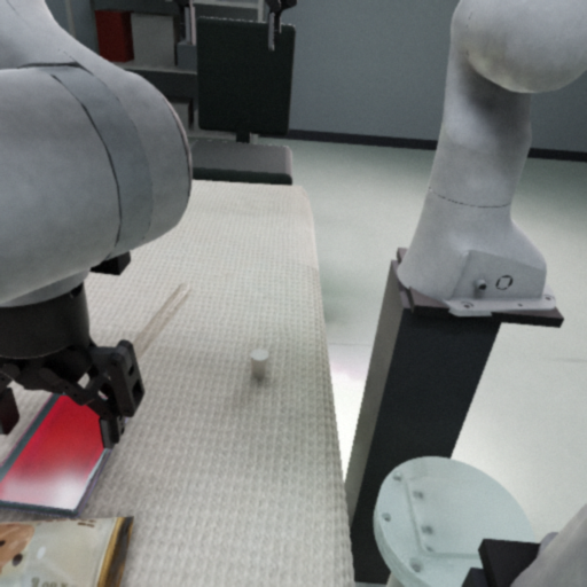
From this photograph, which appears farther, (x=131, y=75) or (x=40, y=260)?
(x=131, y=75)

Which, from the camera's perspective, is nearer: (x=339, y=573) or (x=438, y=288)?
(x=339, y=573)

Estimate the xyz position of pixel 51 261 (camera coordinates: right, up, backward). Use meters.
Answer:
(-0.103, 0.013, -0.211)

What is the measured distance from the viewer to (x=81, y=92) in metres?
0.22

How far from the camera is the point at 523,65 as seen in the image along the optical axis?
18.77 inches

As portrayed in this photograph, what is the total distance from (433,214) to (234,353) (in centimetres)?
32.0

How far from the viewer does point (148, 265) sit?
0.73m

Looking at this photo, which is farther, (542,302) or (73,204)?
(542,302)

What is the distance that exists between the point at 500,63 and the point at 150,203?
1.372 feet

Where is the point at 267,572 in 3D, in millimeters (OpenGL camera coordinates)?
(-19, -207, -368)

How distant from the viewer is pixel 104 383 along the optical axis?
0.41 meters

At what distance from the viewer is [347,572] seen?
1.228 ft

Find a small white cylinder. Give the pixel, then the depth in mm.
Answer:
(260, 355), 531 mm

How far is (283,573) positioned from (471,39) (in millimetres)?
560

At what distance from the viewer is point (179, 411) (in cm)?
49.4

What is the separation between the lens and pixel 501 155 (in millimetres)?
586

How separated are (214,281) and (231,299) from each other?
5.2 cm

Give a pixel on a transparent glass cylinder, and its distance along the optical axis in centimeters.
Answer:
(158, 322), 58.1 centimeters

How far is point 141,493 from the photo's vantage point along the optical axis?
0.41m
